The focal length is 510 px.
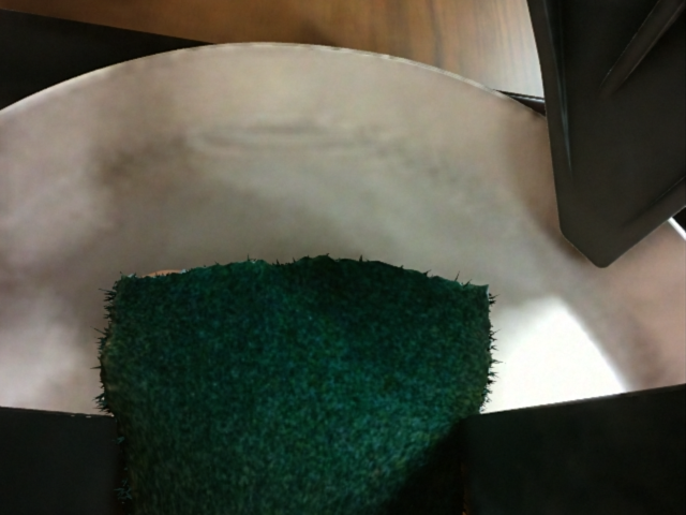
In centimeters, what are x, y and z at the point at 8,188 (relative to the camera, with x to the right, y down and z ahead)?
(-7.4, -1.5, 11.3)

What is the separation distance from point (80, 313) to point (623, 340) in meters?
0.117

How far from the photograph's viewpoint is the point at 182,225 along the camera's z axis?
11.8cm

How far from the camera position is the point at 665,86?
85 mm

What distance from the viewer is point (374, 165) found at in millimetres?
125

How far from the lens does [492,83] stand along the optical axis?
0.472 ft

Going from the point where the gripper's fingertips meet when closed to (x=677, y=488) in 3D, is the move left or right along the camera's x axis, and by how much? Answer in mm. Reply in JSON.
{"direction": "right", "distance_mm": 26}

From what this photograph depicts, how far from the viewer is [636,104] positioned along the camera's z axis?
0.089 m

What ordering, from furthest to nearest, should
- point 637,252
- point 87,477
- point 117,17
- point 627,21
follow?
point 117,17
point 637,252
point 627,21
point 87,477

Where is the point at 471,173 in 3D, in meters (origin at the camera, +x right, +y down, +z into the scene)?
(0.031, -0.020, 0.122)

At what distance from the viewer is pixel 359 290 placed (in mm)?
70

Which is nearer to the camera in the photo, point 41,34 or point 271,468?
point 271,468

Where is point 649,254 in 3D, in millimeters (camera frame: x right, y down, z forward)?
(62, -1, 104)

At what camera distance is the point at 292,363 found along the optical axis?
0.068 metres

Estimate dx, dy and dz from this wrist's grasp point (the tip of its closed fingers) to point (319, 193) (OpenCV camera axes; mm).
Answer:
(3, -46, 38)

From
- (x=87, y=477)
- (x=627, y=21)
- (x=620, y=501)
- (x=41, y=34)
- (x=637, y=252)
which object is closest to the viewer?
(x=620, y=501)

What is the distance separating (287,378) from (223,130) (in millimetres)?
78

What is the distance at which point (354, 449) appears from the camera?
6.5cm

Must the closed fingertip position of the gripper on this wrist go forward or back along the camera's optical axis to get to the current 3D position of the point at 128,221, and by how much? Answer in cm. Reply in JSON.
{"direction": "forward", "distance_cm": 3.5}

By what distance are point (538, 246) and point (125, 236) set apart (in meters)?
0.095

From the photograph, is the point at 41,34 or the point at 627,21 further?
the point at 41,34

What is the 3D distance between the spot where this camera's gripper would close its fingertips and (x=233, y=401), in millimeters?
22

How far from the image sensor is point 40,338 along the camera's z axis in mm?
108

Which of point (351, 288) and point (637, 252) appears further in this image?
point (637, 252)

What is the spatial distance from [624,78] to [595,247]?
35 millimetres

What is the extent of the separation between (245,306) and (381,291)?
1.9cm

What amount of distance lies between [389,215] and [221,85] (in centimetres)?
5.0
